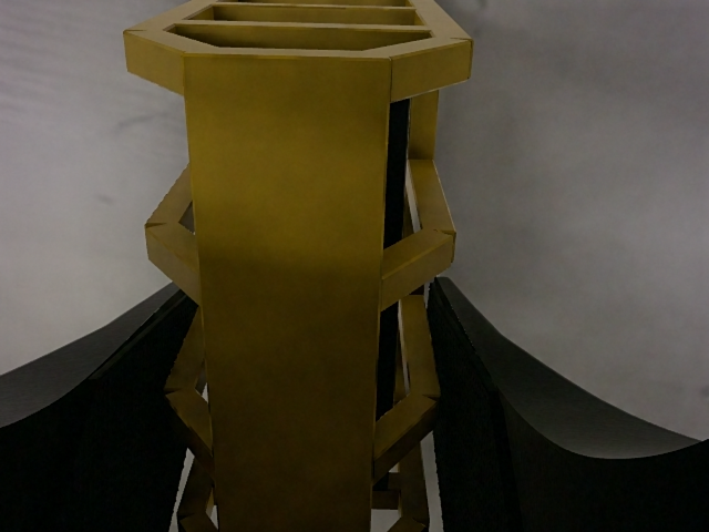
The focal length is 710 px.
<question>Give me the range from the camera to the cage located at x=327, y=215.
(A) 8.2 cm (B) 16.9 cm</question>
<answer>(A)</answer>
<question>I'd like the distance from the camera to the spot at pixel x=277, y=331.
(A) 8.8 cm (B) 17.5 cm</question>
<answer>(A)</answer>
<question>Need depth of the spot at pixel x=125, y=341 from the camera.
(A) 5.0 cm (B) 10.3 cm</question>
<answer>(B)</answer>
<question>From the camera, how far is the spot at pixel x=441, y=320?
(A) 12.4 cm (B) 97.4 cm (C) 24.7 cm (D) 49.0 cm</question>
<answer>(A)</answer>
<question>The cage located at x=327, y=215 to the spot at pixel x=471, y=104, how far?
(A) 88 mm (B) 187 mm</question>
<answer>(A)</answer>
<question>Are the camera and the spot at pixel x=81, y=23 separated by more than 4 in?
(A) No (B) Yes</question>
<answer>(B)</answer>
